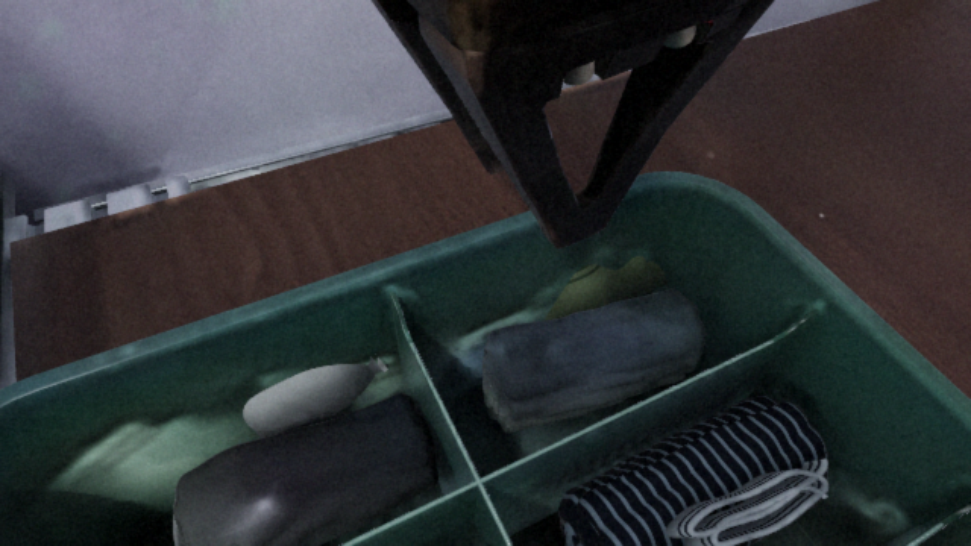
<question>How much does the blue-grey rolled underwear at (618,335) measure along its longest side?</question>
<answer>79 millimeters</answer>
<question>Hey, how wide's the blue-grey rolled underwear at (618,335)?</question>
<answer>46 millimeters</answer>
<question>How distant is the blue-grey rolled underwear at (618,335) from the grey rolled underwear at (307,499)?</question>
<answer>111 millimeters</answer>
